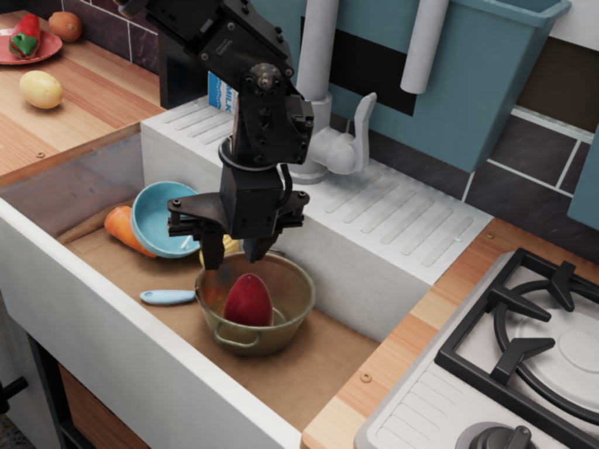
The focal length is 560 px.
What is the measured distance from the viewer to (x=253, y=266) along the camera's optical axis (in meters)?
0.477

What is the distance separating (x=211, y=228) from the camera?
0.380 meters

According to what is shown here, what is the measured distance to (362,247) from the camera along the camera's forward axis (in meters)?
0.425

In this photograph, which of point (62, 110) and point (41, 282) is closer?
point (41, 282)

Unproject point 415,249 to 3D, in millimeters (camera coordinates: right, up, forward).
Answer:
(89, -19, 429)

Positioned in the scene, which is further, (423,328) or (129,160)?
(129,160)

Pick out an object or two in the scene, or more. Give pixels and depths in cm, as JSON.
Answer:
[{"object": "yellow potato", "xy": [39, 85], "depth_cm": 51.2}, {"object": "orange pear-shaped vegetable", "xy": [64, 27], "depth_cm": 64.4}, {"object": "tap lever", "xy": [344, 161], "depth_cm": 44.8}, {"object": "tap spout", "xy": [307, 70], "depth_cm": 43.2}]

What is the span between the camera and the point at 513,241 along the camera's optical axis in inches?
17.71

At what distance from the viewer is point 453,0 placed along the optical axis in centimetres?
36.1

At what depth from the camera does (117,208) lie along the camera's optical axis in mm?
527

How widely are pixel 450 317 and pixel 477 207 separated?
0.149m

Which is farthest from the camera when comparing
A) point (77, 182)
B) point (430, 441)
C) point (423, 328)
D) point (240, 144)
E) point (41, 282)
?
point (77, 182)

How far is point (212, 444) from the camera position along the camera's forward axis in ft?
1.185

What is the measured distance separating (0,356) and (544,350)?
63.4cm

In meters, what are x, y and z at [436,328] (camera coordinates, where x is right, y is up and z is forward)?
(0.090, -0.069, 0.366)

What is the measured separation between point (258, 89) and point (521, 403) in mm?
222

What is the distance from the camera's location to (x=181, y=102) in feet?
1.875

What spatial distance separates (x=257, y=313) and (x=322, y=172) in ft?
0.450
